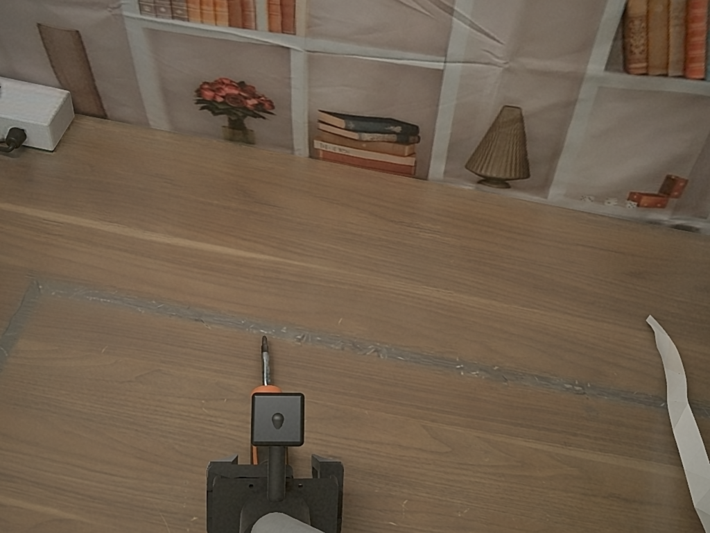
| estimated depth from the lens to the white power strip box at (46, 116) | 1116 millimeters |
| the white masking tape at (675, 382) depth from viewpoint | 984 millimeters |
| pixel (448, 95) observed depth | 1048 millimeters |
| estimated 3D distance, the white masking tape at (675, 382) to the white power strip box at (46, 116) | 791 millimeters |
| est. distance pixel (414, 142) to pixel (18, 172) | 482 millimeters |
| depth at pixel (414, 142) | 1115 millimeters |
